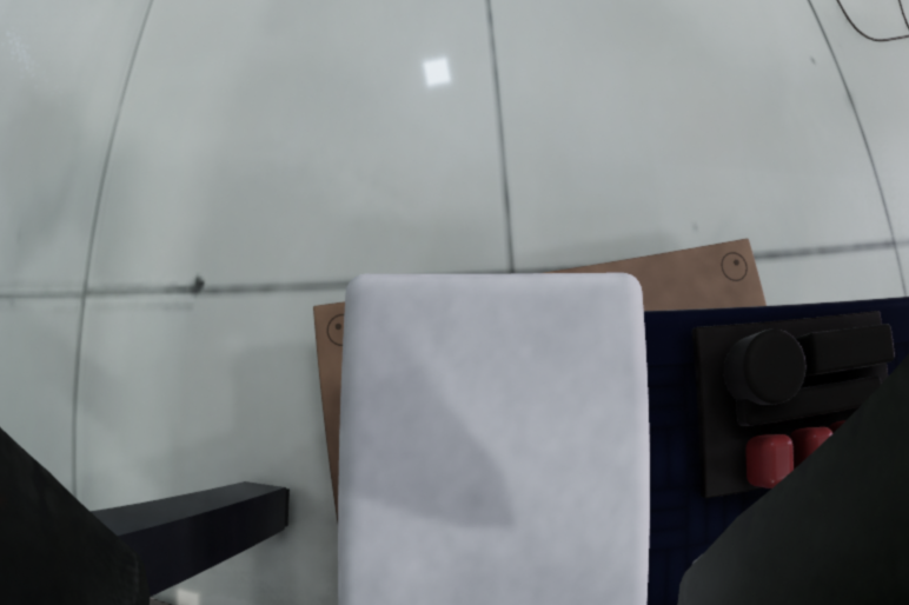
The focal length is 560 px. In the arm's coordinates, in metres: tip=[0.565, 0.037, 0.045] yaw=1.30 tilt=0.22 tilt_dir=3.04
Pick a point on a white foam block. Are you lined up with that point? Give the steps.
White foam block: pixel (539, 452)
Going straight down, the gripper lands at: (416, 533)
Offset right in the picture ≈ 0.025 m
Offset up in the picture ≈ 0.016 m
Picture right, in the arm's axes = (cos(yaw), sin(yaw)) = (cos(1.30), sin(1.30)) = (0.267, 0.964)
Picture up, in the arm's axes = (-sin(yaw), cos(yaw)) = (-0.964, 0.267)
Move = offset right × picture right + offset up × picture up = 0.025 × (0.267, 0.964) + 0.016 × (-0.964, 0.267) = (-0.009, 0.028) m
Target = tip + move = (0.565, 0.037) + (-0.009, 0.028) = (0.556, 0.065) m
Distance to move = √((-0.009)² + 0.028²) = 0.029 m
Lined up (within 0.02 m)? 0.029 ≥ 0.02, so no
